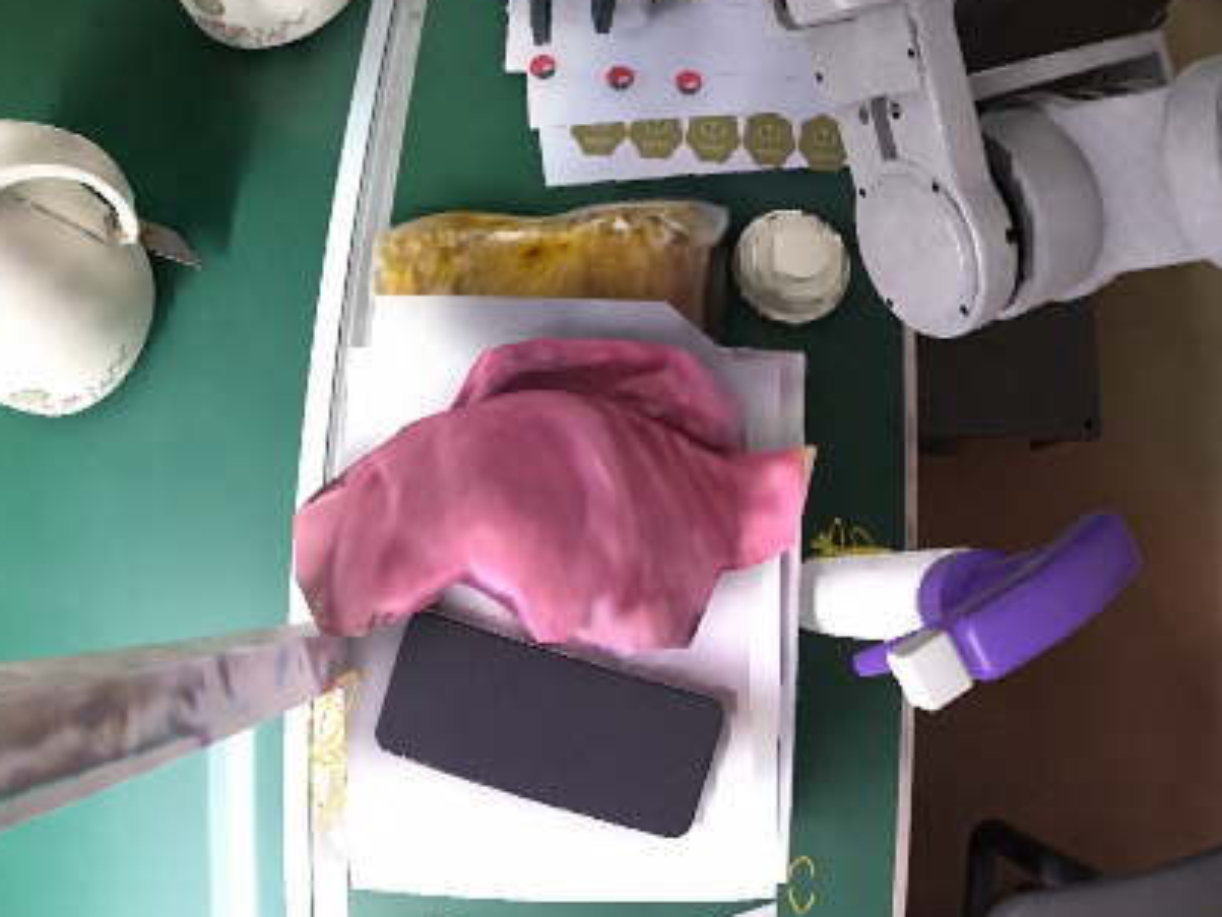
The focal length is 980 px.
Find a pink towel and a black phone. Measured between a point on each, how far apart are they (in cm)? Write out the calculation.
Pink towel: pixel (562, 495), depth ≈ 36.9 cm
Black phone: pixel (617, 720), depth ≈ 43.1 cm
Gap across the image ≈ 11.8 cm
Depth gap = 43.1 - 36.9 = 6.2 cm
Total distance = √(gap across the image² + depth gap²) = √(11.8² + 6.2²) = 13.3 cm
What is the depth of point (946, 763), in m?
1.27
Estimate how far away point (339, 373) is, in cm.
55.8
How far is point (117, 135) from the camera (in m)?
0.58
